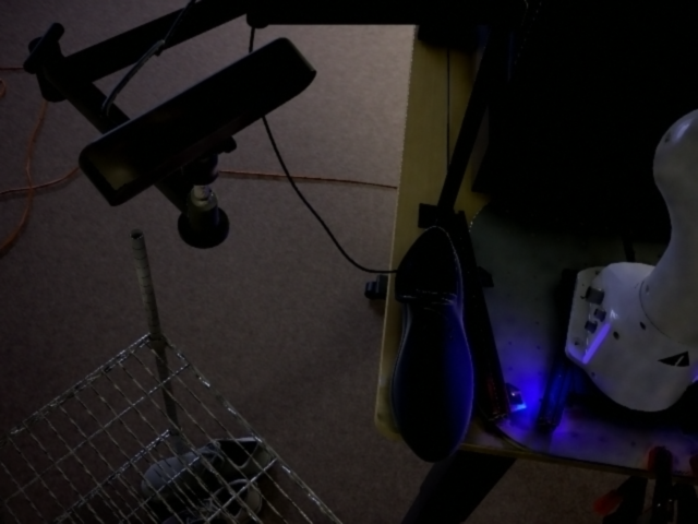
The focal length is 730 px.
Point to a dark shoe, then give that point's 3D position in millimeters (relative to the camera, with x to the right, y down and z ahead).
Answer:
(435, 316), at (110, 68, 919)

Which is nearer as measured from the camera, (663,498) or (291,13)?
(291,13)

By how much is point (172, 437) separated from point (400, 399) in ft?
3.15

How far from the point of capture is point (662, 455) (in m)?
0.92

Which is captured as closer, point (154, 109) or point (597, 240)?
point (154, 109)

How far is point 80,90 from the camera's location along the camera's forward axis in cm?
61.5

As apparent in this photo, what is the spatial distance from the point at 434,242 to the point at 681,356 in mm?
353

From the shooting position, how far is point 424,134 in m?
1.24

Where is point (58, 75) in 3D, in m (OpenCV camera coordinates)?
(-0.249, -0.159, 0.622)

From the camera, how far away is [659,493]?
886 millimetres

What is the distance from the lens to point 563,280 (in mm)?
1059

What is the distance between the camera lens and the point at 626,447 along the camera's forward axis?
93.9 cm

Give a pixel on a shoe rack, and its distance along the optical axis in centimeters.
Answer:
(159, 338), 134.8 centimeters

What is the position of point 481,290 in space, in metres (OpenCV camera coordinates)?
(0.187, 0.041, 1.026)

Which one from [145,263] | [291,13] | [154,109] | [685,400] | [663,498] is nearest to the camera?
[154,109]

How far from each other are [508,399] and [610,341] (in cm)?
14.6

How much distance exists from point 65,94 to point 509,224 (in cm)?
71.8

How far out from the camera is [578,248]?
1127mm

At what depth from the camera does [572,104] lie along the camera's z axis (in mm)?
1161
